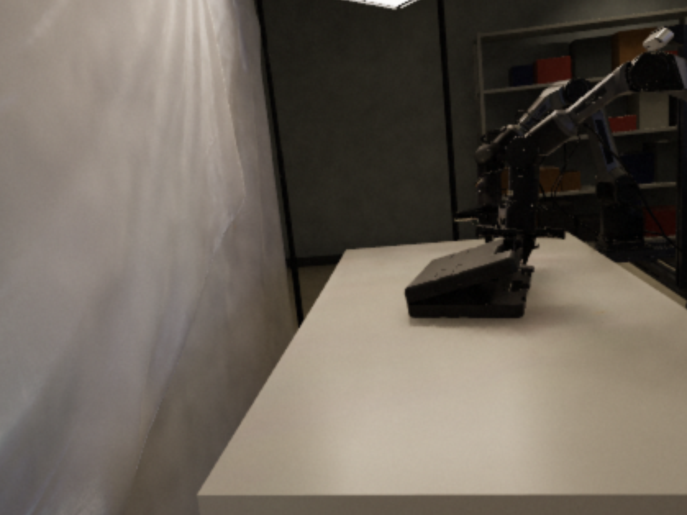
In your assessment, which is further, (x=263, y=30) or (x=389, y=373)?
(x=263, y=30)

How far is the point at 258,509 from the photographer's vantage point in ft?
2.061

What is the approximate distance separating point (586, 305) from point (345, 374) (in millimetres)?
505

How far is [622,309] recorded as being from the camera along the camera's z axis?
110.5 cm

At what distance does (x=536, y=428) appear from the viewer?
2.314ft

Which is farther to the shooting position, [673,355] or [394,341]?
[394,341]

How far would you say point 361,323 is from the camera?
1.172m

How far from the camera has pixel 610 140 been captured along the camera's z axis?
4.986 ft

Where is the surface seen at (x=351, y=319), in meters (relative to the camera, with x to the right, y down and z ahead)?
(0.016, 0.121, 1.210)

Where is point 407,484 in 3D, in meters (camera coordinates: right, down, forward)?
(0.064, 0.228, 0.618)

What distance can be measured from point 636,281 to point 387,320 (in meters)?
0.534

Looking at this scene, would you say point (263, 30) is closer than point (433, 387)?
No

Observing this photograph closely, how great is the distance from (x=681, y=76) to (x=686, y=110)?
1.023 feet

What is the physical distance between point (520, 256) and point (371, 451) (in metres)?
0.616

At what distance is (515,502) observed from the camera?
58.6cm

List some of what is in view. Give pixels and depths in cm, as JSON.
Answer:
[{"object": "black carrying case", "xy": [463, 284], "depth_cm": 112.1}]

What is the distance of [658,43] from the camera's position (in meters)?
1.265

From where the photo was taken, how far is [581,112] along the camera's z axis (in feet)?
3.545
